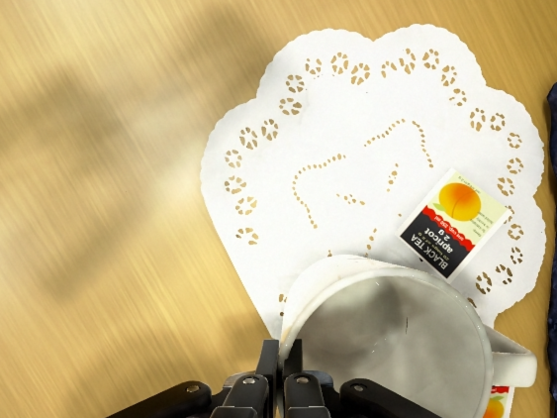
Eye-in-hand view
Are the gripper fingertips closer than 0.3 m to the tea packet @ (457,205)? True or false? -> true
Is my end effector aligned on the white doily @ (280,253) inside 0.02 m? True or false? -> false
How far is the white doily @ (280,253) from me, looking through this camera? In m, please. Just the number. -> 0.251
